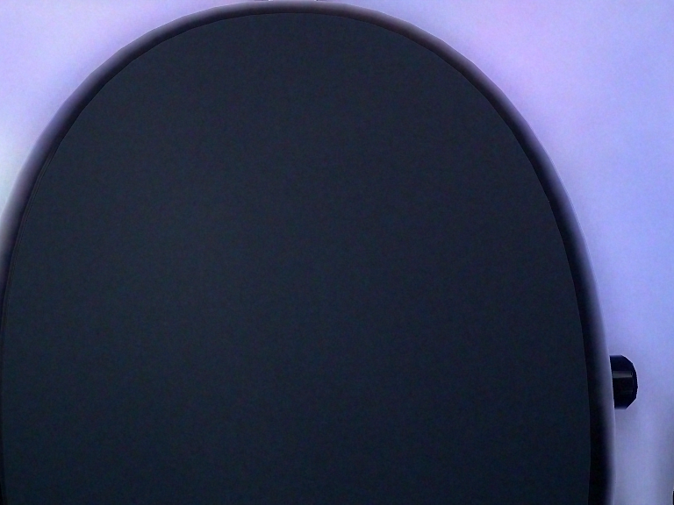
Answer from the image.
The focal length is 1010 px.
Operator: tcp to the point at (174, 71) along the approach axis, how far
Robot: 0.014 meters
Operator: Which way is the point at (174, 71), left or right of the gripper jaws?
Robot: Left
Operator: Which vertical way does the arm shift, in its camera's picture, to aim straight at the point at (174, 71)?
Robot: Up
